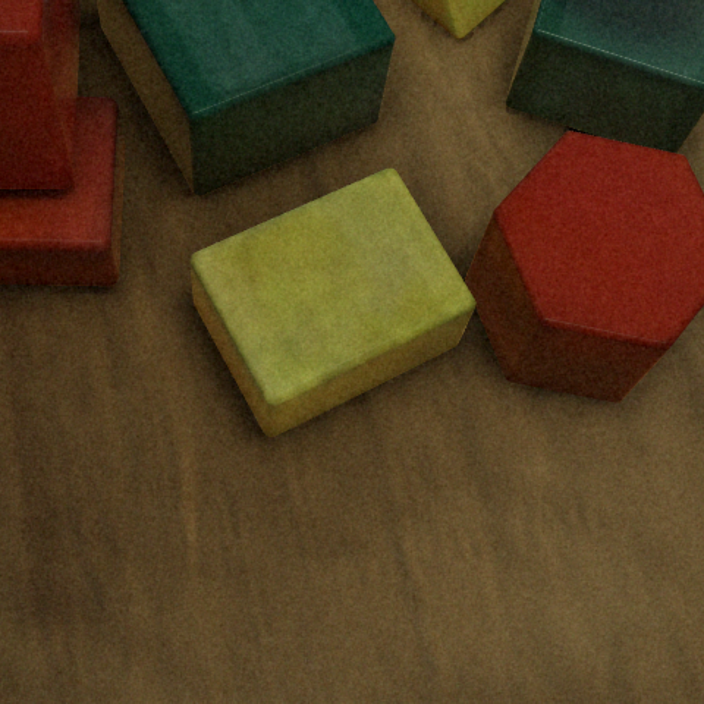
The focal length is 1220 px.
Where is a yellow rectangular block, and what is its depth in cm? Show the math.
Location: (279, 324)
Edge pixels: (220, 351), (439, 242)
Size in pixels = √((439 − 220)² + (351 − 242)²) = 245 px
Physical size ≈ 4.0 cm
Distance from the camera = focal length × physical size / size in pixels = 1220 × 4.0 / 245 = 19.9 cm
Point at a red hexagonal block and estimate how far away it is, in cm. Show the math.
Location: (572, 299)
Edge pixels: (501, 368), (687, 161)
Size in pixels = √((687 − 501)² + (368 − 161)²) = 278 px
Physical size ≈ 4.6 cm
Distance from the camera = focal length × physical size / size in pixels = 1220 × 4.6 / 278 = 20.2 cm
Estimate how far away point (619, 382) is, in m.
0.203
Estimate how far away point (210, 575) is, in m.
0.193
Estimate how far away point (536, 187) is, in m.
0.194
